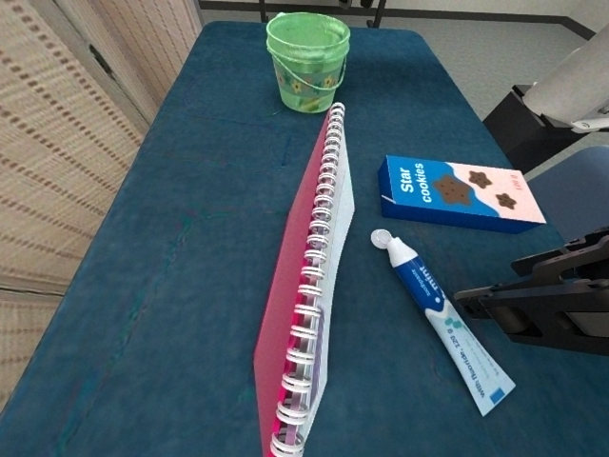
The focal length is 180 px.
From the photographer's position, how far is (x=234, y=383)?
0.639ft

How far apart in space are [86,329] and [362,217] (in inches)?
14.71

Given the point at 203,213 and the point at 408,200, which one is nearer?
the point at 408,200

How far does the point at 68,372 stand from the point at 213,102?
0.481 meters

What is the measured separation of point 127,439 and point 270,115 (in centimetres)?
50.0

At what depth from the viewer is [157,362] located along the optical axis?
200mm

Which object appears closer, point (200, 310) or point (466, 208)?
point (200, 310)

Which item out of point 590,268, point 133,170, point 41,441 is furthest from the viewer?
point 133,170

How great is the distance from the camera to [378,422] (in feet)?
0.610

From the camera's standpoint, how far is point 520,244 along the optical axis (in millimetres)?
282

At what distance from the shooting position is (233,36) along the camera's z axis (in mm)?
552

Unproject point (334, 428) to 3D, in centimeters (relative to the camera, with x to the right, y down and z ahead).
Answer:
(3.0, 19.8, 18.2)

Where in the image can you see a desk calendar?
[316, 255]

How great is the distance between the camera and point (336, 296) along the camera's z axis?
23.7 centimetres

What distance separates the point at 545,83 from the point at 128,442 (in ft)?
3.050

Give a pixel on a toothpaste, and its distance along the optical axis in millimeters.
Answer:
[495,382], 199 millimeters

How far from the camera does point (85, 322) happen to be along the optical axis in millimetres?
213

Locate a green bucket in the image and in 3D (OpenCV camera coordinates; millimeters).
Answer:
[304, 69], at (-1, -278, 322)

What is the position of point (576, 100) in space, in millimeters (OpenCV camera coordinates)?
(576, -271, 391)

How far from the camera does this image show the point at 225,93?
422 millimetres
